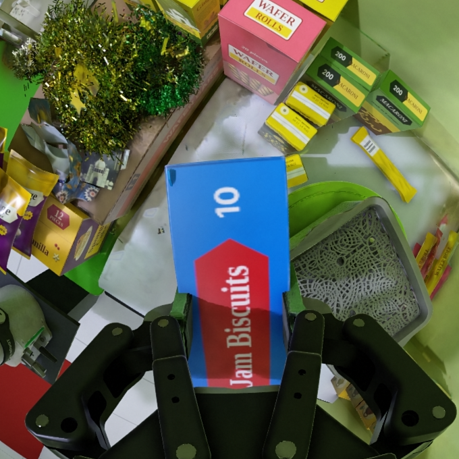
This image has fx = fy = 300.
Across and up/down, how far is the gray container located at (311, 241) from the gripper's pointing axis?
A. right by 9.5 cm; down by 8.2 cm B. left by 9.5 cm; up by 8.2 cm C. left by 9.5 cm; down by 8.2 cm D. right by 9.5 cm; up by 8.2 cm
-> A
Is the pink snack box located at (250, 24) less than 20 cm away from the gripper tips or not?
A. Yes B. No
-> B
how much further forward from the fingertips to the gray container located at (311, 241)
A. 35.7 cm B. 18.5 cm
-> B
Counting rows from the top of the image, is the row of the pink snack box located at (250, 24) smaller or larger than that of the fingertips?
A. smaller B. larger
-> A
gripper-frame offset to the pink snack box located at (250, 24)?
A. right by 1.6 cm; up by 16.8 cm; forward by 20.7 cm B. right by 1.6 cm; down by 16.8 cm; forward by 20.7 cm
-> A
